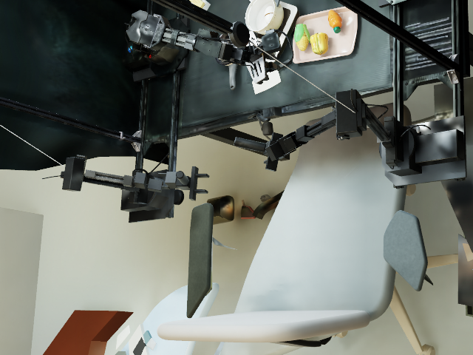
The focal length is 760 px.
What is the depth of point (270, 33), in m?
2.108
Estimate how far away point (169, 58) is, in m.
2.609
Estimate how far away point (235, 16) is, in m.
2.491
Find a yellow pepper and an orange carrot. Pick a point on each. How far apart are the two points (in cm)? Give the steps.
Yellow pepper: at (321, 40), depth ~ 216.9 cm
Orange carrot: at (337, 24), depth ~ 215.5 cm
Gap across the image ~ 6.1 cm
Depth gap = 216.9 - 215.5 = 1.4 cm
Distance = sqrt(gap across the image**2 + depth gap**2) = sqrt(6.1**2 + 1.4**2) = 6.3 cm
